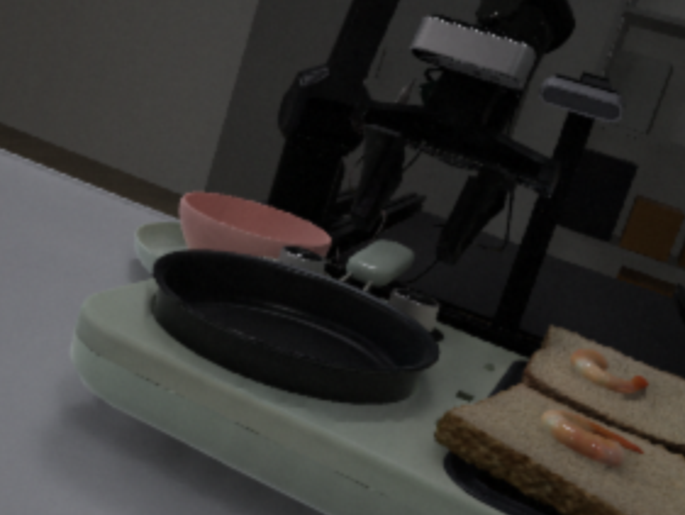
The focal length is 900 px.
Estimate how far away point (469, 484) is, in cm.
38.8
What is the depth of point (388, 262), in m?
0.594
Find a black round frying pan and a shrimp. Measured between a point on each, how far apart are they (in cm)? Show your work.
Black round frying pan: at (298, 342), depth: about 52.8 cm
Shrimp: at (576, 430), depth: about 40.6 cm
Offset across the image: about 12.7 cm
Depth offset = 52.8 - 40.6 = 12.2 cm
Total distance = sqrt(offset across the image^2 + depth offset^2) = sqrt(12.7^2 + 12.2^2) = 17.6 cm
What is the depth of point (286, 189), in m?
1.066
